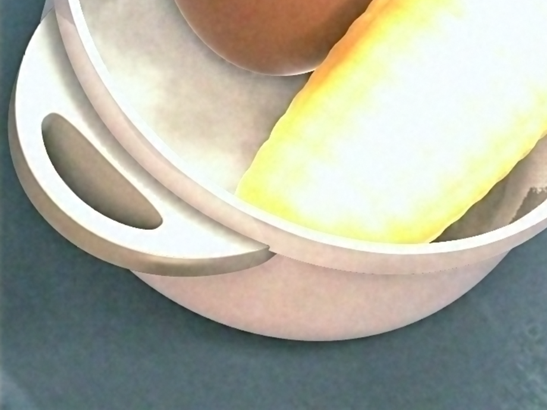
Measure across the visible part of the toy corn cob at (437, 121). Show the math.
Actual span ≈ 4.2 cm
Edge pixels: (341, 37), (502, 178)
Span in pixels = √((502 − 341)² + (178 − 37)²) = 214 px
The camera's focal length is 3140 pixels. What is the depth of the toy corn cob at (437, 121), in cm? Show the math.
Distance = focal length × actual span / span in pixels = 3140 × 4.2 / 214 = 61.6 cm
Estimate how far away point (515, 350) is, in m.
0.641
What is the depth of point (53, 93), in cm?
58.0
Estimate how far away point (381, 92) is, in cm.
59.7
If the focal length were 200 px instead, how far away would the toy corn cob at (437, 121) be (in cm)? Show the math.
Distance = focal length × actual span / span in pixels = 200 × 4.2 / 214 = 3.9 cm
